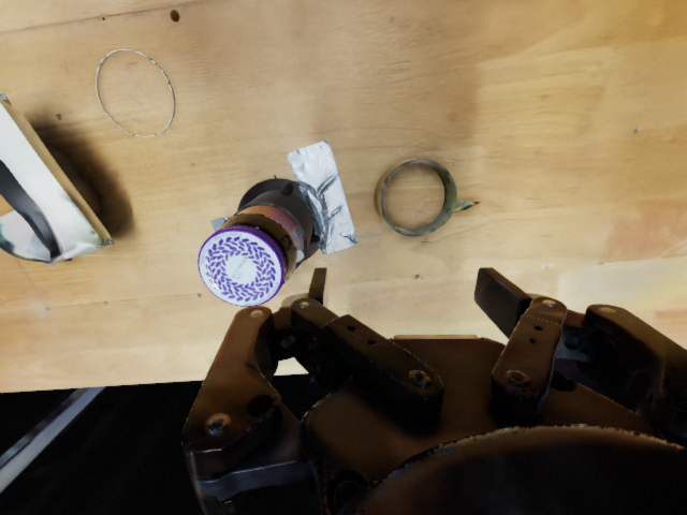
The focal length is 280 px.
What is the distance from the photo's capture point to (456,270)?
13.88 inches

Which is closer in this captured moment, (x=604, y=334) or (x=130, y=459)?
(x=604, y=334)

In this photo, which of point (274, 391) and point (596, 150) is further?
point (596, 150)

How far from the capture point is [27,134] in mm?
243

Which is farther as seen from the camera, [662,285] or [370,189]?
[662,285]

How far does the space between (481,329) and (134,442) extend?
76.8cm

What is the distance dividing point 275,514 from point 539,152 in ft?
2.275

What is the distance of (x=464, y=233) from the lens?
334 millimetres

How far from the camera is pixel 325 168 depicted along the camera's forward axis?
0.310m

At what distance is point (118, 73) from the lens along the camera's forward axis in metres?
0.281

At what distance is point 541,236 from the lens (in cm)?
33.3

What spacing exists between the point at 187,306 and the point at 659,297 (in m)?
0.625

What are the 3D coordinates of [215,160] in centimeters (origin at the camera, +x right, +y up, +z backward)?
(-14.3, 10.8, -31.0)

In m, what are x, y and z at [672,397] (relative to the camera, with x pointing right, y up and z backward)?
(0.082, -0.035, -0.069)

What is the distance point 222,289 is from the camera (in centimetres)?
21.7

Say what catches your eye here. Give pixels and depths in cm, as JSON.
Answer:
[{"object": "black jar holder", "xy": [268, 194], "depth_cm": 29.0}]

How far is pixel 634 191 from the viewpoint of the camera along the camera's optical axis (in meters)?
0.311

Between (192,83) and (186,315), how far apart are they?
288 mm
